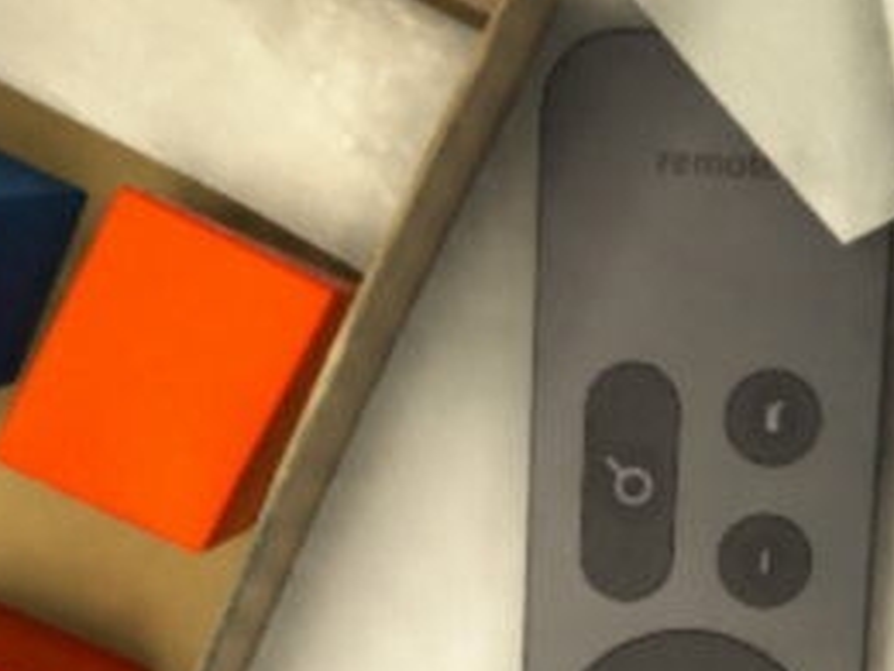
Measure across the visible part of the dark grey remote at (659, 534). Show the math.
Real span ≈ 4.8 cm
Opposite edges: (526, 529), (873, 543)
Apparent span = sqrt((873 - 526)^2 + (543 - 529)^2) = 347 px
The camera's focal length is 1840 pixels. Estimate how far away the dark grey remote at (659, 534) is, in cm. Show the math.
Depth = focal length * real span / apparent span = 1840 * 4.8 / 347 = 25.5 cm
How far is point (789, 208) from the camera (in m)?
0.246
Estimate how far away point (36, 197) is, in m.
0.237
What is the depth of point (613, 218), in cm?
24.6
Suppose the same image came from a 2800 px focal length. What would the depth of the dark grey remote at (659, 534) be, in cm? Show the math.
Depth = focal length * real span / apparent span = 2800 * 4.8 / 347 = 38.7 cm
